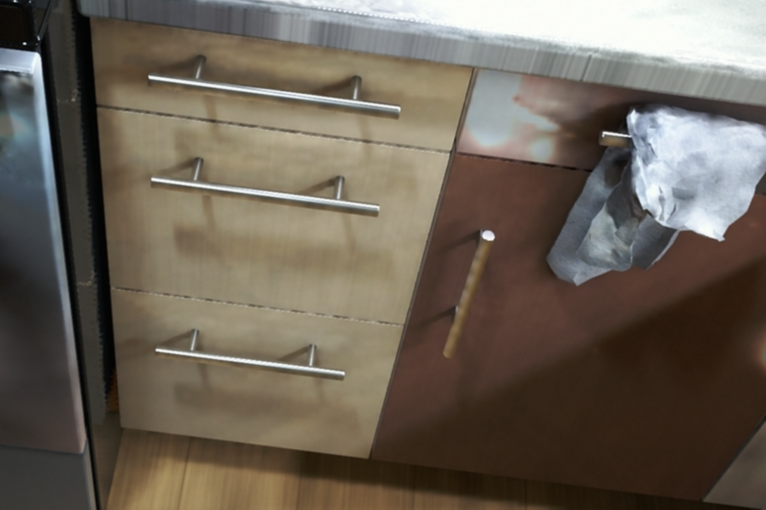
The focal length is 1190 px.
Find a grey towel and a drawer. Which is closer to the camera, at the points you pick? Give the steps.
Grey towel: pixel (617, 205), depth ≈ 98.8 cm
Drawer: pixel (321, 370), depth ≈ 126.6 cm
Depths: 98.8 < 126.6
Answer: grey towel
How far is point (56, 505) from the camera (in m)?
1.388
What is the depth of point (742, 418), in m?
1.325
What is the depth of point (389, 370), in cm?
131.6
